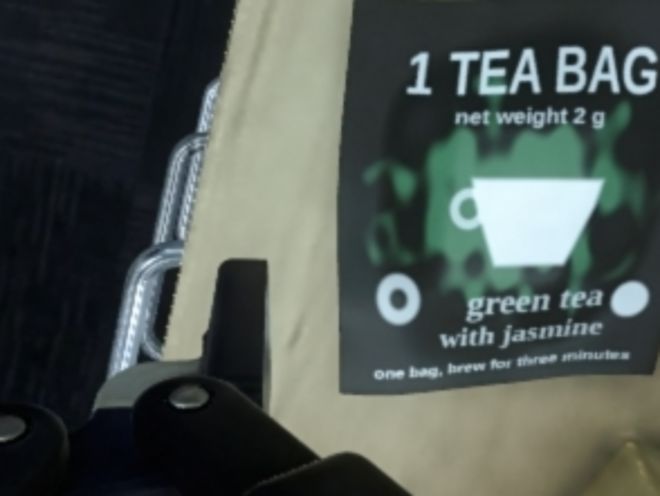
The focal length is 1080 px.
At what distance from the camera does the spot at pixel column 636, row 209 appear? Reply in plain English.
Depth: 19.6 cm.
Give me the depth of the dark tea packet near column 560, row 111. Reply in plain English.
Looks like 18.8 cm.
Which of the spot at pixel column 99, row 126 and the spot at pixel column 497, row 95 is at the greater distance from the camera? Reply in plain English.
It's the spot at pixel column 99, row 126.
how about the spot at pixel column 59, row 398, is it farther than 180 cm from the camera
no
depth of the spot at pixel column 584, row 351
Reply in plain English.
Depth: 20.5 cm.
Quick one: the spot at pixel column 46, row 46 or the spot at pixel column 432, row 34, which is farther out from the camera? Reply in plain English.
The spot at pixel column 46, row 46 is more distant.
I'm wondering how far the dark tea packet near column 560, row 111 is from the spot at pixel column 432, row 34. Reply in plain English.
roughly 2.6 cm
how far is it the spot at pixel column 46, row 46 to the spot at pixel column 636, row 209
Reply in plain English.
I'd say 94.1 cm.
